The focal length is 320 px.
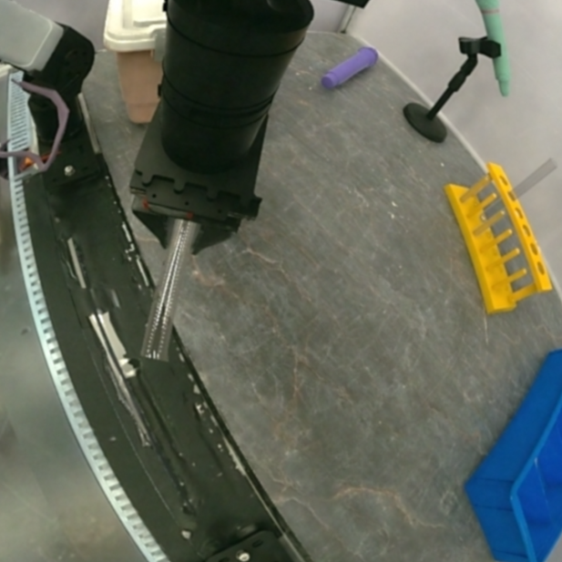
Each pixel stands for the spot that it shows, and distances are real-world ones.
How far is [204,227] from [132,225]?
0.544 feet

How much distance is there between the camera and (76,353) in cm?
25.8

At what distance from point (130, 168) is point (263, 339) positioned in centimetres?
25.9

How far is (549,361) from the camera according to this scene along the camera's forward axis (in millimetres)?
433

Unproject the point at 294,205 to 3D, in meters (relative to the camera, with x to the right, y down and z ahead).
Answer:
(0.018, -0.094, 0.399)

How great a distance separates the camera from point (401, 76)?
0.673m

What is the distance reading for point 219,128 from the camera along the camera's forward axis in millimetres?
136

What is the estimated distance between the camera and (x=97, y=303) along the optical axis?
28.4cm

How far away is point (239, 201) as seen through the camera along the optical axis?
18.8 cm

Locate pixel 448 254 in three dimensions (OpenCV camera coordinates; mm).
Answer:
(259, -39, 455)

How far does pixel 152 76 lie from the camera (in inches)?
11.93

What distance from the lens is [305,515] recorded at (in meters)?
0.266

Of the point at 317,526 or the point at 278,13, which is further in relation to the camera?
the point at 317,526

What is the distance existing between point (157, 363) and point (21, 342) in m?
0.144

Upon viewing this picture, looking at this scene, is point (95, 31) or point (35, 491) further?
point (95, 31)

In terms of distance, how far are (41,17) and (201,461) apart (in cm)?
44.6

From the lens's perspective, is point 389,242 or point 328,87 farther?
point 328,87

